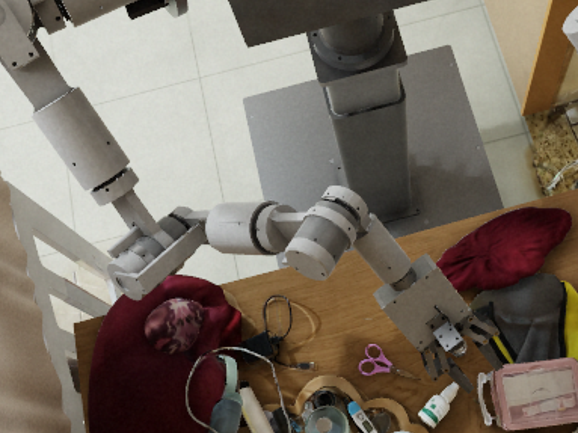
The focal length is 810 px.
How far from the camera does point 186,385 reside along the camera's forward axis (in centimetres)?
122.6

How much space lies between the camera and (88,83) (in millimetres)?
2717

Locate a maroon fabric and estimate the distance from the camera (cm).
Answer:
(500, 267), 127.2 cm

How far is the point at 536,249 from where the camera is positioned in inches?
50.25

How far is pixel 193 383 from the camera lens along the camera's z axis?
1.222 m

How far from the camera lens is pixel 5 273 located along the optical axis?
132.6cm

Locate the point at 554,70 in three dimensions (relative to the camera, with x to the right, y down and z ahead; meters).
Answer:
(0.735, -0.405, 2.193)

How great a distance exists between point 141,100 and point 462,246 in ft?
5.328

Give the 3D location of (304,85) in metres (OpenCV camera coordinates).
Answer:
(0.041, -0.345, 2.120)

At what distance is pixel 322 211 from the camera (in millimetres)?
940

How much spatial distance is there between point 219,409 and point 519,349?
47.4cm

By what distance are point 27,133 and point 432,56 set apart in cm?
137.5

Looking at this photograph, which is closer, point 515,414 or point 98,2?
point 98,2

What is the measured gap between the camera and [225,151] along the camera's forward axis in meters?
2.556

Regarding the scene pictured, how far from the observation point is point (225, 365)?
1260mm

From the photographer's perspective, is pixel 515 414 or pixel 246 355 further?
pixel 246 355

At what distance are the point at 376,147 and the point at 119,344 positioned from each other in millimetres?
617
